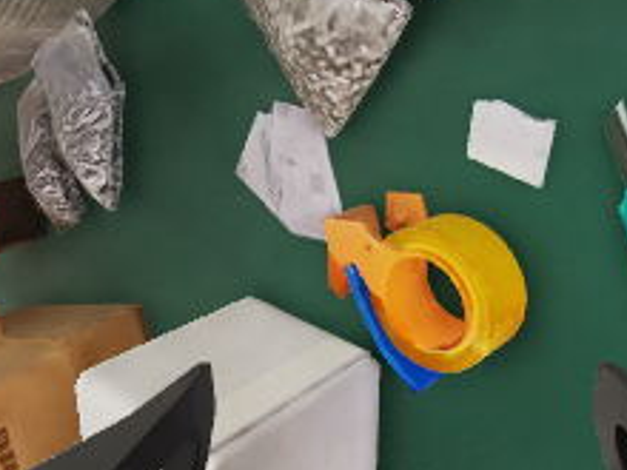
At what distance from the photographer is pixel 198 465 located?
15.5cm

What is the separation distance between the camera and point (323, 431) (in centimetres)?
56.7

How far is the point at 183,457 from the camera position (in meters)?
0.15

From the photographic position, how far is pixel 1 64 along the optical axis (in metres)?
0.79

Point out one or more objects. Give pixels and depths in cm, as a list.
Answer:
- orange tape dispenser [494,291]: 45.2 cm

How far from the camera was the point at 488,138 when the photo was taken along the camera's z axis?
0.47 m

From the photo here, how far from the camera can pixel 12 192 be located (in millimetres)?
996

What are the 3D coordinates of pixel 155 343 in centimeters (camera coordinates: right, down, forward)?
(-13.3, 9.0, 62.3)

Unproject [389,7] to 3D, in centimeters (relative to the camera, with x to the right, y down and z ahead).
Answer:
(5.1, -15.2, 44.9)

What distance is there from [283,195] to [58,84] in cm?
30.8

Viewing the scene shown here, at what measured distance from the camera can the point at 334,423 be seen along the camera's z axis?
57.5cm

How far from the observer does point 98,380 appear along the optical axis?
57.5 centimetres
